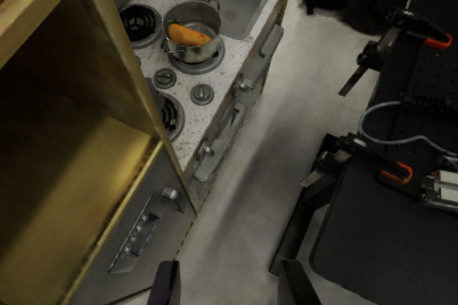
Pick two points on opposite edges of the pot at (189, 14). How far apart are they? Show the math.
True span ≈ 13.8 cm
Edges: (191, 0), (191, 62)
Span in the image = 62 − 0 = 62 px
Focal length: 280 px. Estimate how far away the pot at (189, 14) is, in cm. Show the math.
Depth = focal length × true span / span in the image = 280 × 13.8 / 62 = 62.3 cm
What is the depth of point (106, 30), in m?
0.207
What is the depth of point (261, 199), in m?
1.121
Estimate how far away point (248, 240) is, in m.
1.069
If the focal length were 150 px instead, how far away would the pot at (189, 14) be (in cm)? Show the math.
Depth = focal length × true span / span in the image = 150 × 13.8 / 62 = 33.4 cm
